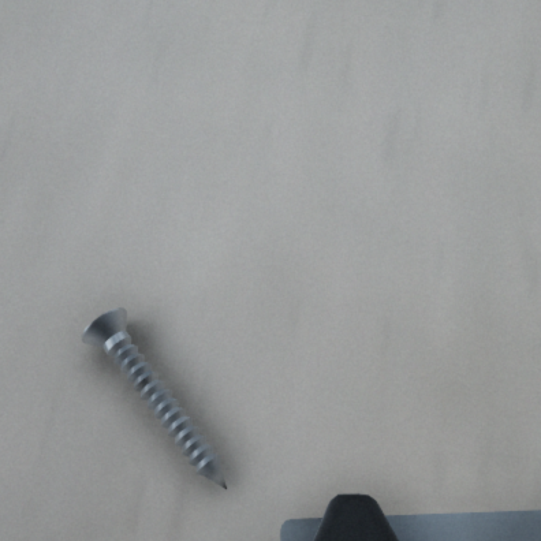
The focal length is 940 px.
Q: So how far away from us is pixel (470, 485) in this picture (inches)? A rough figure will do. Just the number.
A: 5
Q: Camera-to-pixel (317, 94) range (inches)? A rough figure will do. Just the number.
A: 6
Q: What is the depth value of pixel (99, 107) (inches)? A rough figure will do. Just the number.
A: 6
Q: Estimate depth: pixel (447, 537). (Unit: inches) A rough figure will do. Just the number.
A: 5
Q: Estimate how far from the lens pixel (38, 364) is. (Unit: inches) A rough figure will do. Just the number.
A: 5
Q: camera to pixel (137, 409) distance pls
(Unit: inches) A rough figure will do. Just the number.
A: 5
